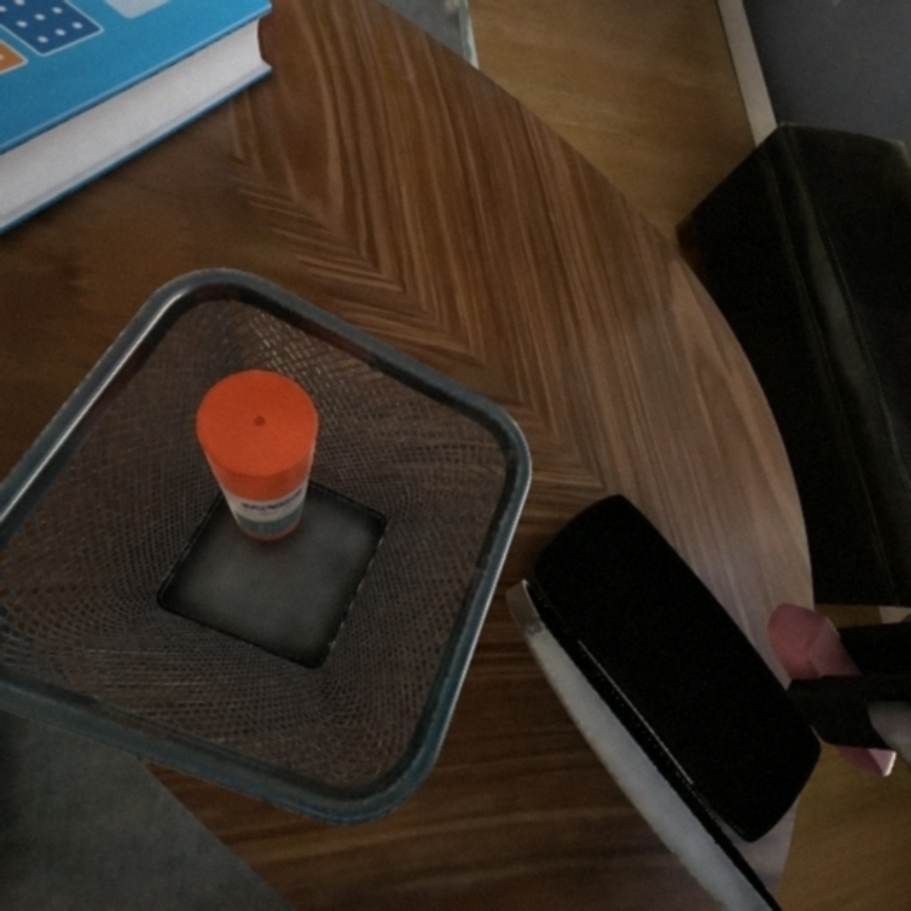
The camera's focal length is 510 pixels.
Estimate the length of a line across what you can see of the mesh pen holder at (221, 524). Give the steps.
Physical size ~ 9.9 cm
Edge pixels: (24, 455), (485, 618)
Size in the image = sqrt((485 - 24)**2 + (618 - 455)**2) = 489 px
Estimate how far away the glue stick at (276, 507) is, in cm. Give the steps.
Physical size ~ 2.3 cm
Edge pixels: (232, 513), (302, 505)
Size in the image = sqrt((302 - 232)**2 + (513 - 505)**2) = 70 px
Depth = focal length * physical size / size in the image = 510 * 2.3 / 70 = 16.8 cm
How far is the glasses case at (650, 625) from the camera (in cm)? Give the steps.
Physical size ~ 16.1 cm
Edge pixels: (567, 521), (792, 804)
Size in the image = sqrt((792 - 567)**2 + (804 - 521)**2) = 362 px
Depth = focal length * physical size / size in the image = 510 * 16.1 / 362 = 22.7 cm
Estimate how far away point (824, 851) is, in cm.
133.0
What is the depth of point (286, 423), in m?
0.120
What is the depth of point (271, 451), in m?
0.117
